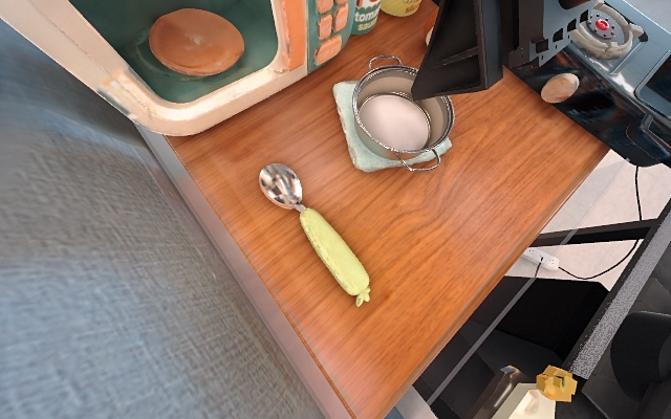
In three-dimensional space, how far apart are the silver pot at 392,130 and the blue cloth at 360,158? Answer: In the real scene, the silver pot at 392,130 and the blue cloth at 360,158 are separated by 1.9 inches, point to point.
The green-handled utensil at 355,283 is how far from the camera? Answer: The green-handled utensil at 355,283 appears at a camera distance of 6.8 inches.
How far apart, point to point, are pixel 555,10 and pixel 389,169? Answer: Taking depth into account, pixel 555,10 and pixel 389,169 are 5.5 inches apart.
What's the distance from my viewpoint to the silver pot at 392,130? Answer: Relative to the camera, the silver pot at 392,130 sits at a depth of 8.7 inches.
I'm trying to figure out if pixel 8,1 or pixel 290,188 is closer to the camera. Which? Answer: Of pixel 8,1 and pixel 290,188, the camera is closer to pixel 8,1.
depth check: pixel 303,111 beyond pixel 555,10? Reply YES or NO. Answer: YES
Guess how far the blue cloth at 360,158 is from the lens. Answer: From the viewpoint of this photo, the blue cloth at 360,158 is 8.3 inches away.
